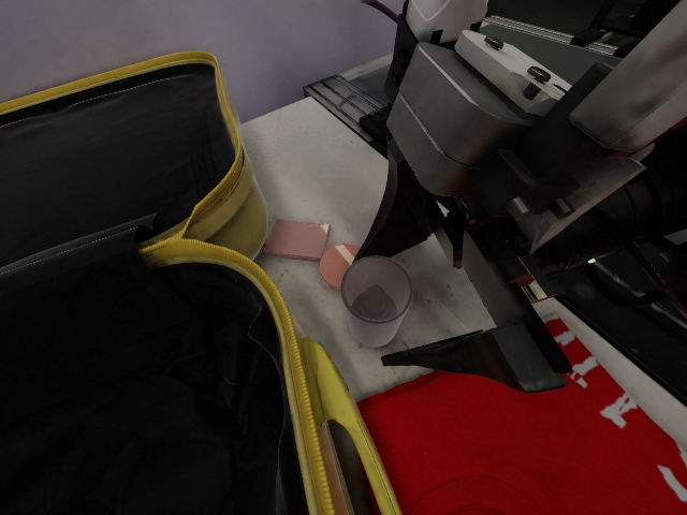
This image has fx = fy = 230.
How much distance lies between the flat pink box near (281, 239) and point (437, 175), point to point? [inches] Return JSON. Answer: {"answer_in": 9.7}
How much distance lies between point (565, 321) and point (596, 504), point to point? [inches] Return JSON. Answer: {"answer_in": 5.3}
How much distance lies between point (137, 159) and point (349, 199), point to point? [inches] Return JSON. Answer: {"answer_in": 9.6}
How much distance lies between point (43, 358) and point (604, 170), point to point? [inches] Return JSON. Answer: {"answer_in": 12.7}
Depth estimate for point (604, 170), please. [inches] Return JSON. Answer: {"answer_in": 2.5}
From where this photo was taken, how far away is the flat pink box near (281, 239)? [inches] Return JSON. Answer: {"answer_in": 11.3}
